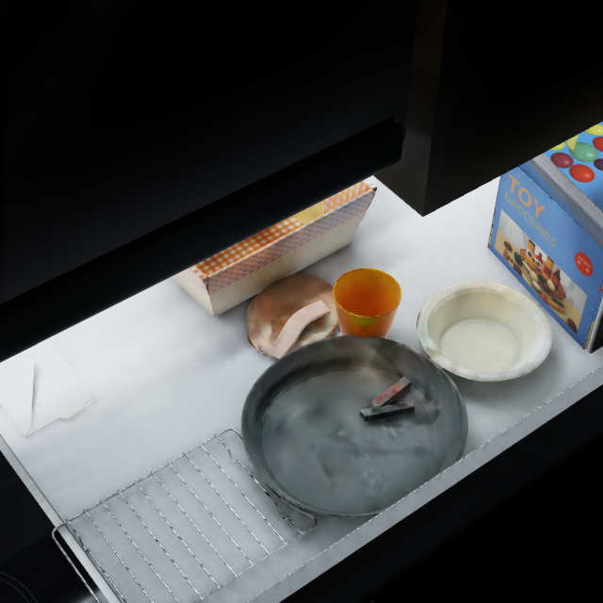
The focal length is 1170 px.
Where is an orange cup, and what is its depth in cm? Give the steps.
Pixel: (373, 298)
Edges: (364, 337), (369, 268)
Apparent size = √((369 - 364)² + (337 - 268)²) = 69 px
True size ≈ 8.4 cm
Distance from the camera = focal length × true size / apparent size = 1170 × 8.4 / 69 = 142.4 cm
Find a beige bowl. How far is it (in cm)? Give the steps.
Pixel: (461, 329)
Edges: (416, 331), (551, 331)
Apparent size = 551 - 416 = 135 px
True size ≈ 15.8 cm
Distance from the camera = focal length × true size / apparent size = 1170 × 15.8 / 135 = 136.9 cm
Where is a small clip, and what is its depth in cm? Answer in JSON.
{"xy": [378, 404], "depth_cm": 132.2}
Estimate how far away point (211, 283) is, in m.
1.35
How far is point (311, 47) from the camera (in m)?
0.66
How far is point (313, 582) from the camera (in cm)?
107.5
